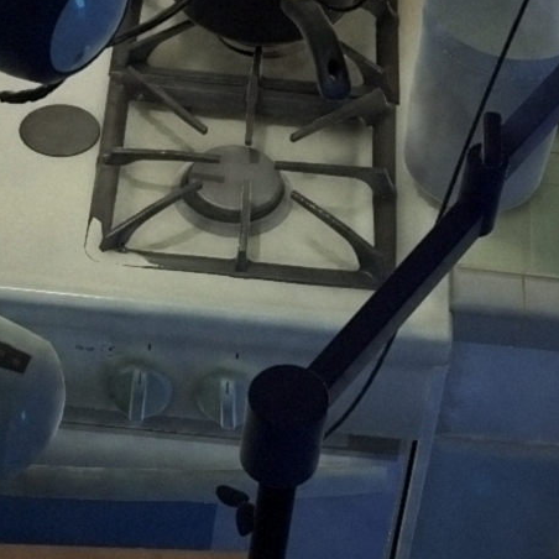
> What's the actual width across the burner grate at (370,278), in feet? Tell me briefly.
Approximately 1ft.
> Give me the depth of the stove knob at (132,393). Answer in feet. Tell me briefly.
I'd say 7ft.
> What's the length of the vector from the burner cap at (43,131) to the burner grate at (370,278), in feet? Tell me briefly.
1ft
